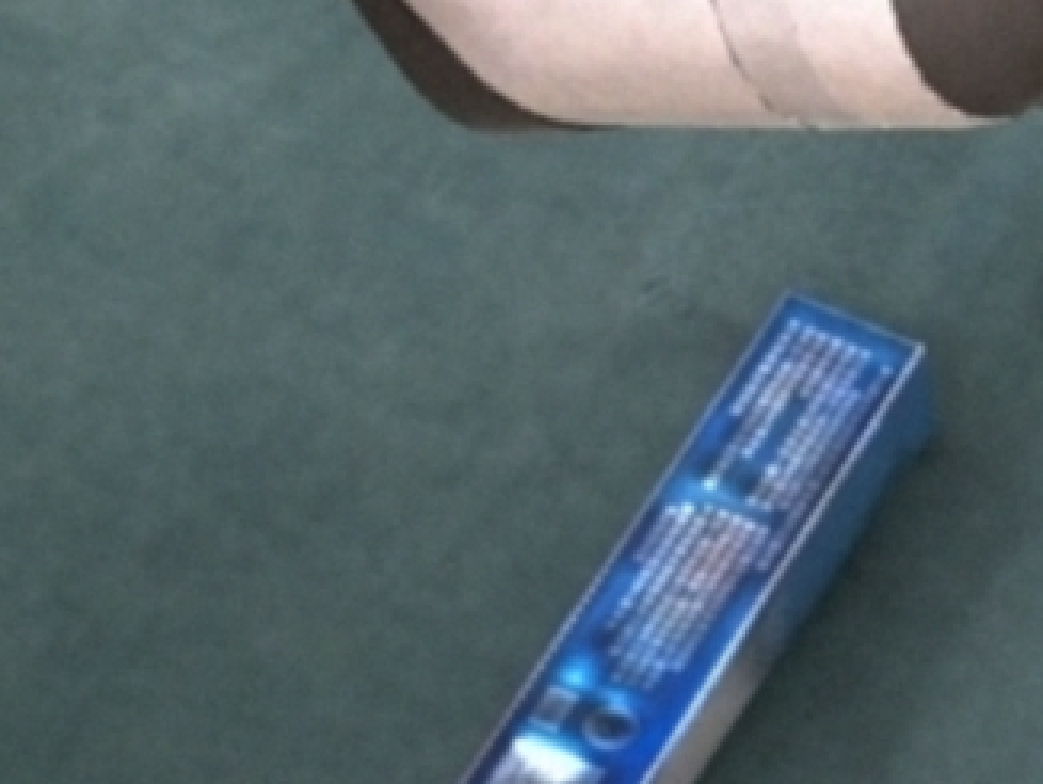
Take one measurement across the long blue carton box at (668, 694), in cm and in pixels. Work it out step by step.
True span ≈ 5.5 cm
Endpoints: (563, 624), (725, 732)
Span in pixels = √((725 − 563)² + (732 − 624)²) = 195 px
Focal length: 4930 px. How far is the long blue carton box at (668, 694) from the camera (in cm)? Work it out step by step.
Depth = focal length × true span / span in pixels = 4930 × 5.5 / 195 = 139.1 cm
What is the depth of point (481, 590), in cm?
139.7
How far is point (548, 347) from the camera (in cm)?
145.5
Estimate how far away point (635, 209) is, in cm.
148.9
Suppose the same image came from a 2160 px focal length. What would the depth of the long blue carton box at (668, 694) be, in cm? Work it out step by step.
Depth = focal length × true span / span in pixels = 2160 × 5.5 / 195 = 60.9 cm
